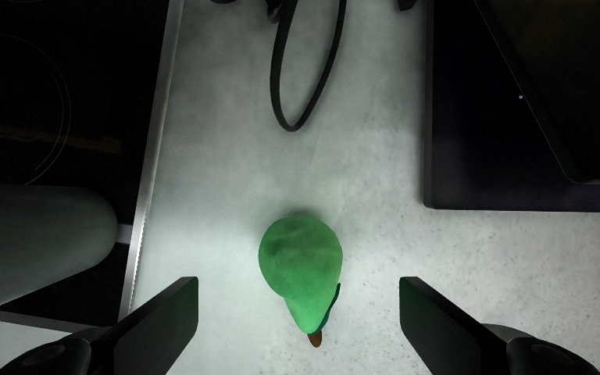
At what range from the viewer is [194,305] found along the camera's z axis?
0.259 ft

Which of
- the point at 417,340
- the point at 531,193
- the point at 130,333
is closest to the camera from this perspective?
the point at 130,333

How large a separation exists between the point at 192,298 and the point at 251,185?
0.12 m

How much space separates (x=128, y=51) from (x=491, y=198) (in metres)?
0.34

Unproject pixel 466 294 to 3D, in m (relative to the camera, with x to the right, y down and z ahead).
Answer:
(0.149, 0.096, 0.187)

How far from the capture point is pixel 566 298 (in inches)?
7.34

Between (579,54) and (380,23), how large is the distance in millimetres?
135

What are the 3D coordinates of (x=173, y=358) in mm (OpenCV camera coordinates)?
(-40, 54, 65)

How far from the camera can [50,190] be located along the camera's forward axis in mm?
148

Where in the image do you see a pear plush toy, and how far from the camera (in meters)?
(298,254), 0.124 meters

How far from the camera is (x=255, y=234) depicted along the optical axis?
188 millimetres

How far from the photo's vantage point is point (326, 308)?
0.14m

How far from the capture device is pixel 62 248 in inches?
5.42

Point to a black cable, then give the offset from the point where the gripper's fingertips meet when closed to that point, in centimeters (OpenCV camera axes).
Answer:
(291, 5), offset (-0.4, -12.9, 0.2)

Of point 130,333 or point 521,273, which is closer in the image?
point 130,333

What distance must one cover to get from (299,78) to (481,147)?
0.541ft

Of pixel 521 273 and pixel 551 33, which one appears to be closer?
pixel 551 33

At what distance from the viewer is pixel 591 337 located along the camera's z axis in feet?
0.61

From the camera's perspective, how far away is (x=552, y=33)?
0.11m
